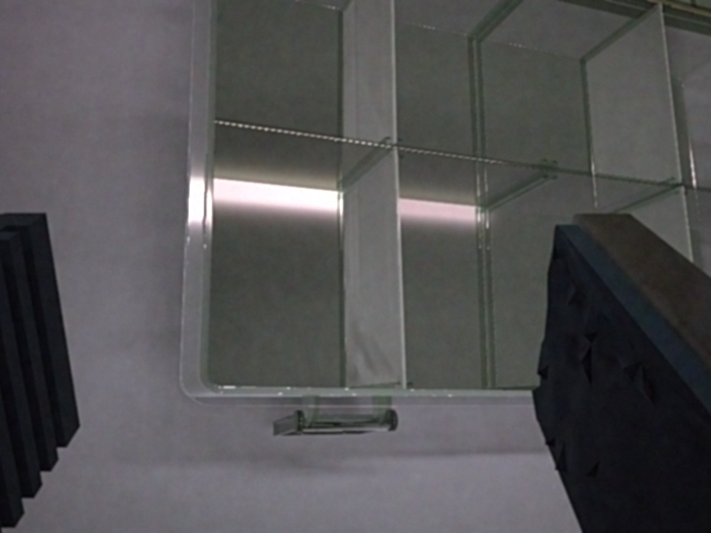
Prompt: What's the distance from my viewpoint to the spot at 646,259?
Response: about 6.0 centimetres

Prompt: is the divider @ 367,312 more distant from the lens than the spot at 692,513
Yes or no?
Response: yes

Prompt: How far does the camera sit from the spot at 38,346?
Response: about 7.0 centimetres

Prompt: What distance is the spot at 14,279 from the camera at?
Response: about 6.6 centimetres

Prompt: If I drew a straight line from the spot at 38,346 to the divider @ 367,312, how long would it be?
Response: about 13.7 centimetres

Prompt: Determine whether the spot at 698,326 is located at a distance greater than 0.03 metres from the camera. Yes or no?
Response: yes

